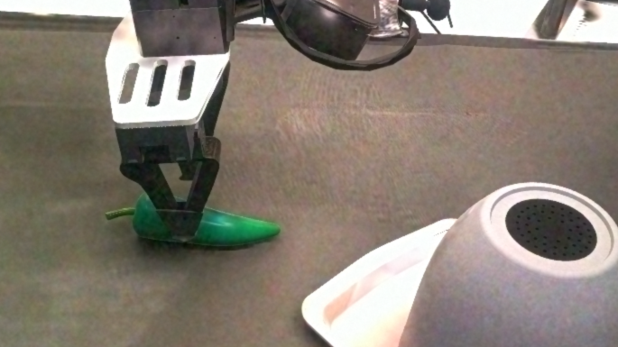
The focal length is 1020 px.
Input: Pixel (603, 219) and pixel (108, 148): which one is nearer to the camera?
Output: pixel (603, 219)
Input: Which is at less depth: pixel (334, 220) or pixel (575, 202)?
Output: pixel (575, 202)
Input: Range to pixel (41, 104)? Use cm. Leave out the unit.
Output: 74.1
